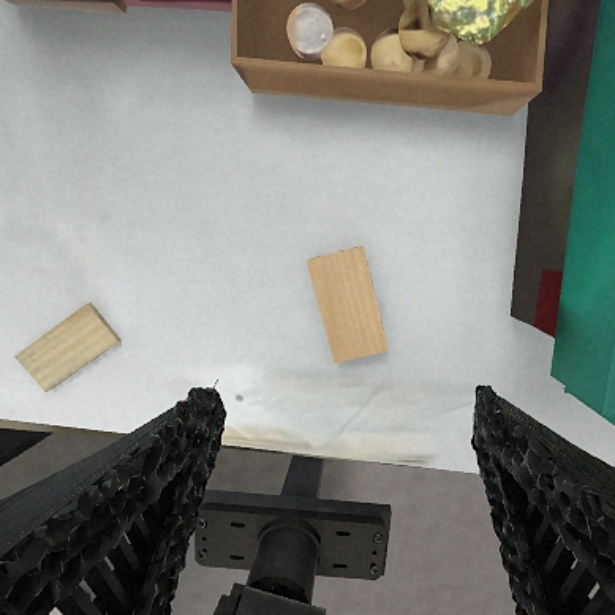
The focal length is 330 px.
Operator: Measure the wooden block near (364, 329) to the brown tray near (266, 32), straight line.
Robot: 26.7 centimeters
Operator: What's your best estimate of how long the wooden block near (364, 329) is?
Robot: 9.8 centimeters
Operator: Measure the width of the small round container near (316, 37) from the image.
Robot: 3.8 centimeters
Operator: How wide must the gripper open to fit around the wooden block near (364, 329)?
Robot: 5.2 centimeters
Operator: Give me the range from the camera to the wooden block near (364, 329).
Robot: 29.7 centimeters
